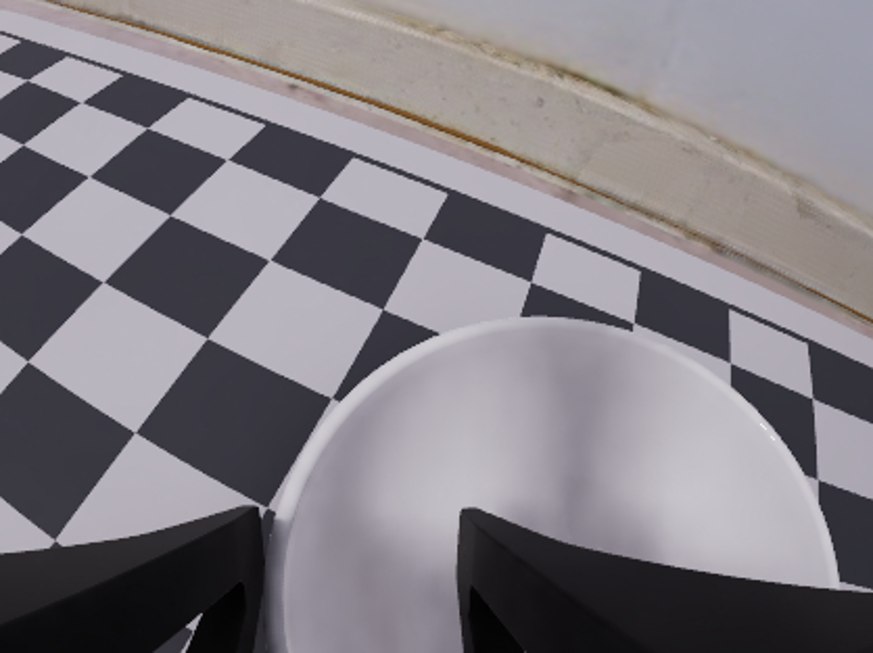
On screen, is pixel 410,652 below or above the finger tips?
below

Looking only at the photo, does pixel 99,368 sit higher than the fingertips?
yes

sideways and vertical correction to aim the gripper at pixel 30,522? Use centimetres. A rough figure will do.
left by 9, down by 3

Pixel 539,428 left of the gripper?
no

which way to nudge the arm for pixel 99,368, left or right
left

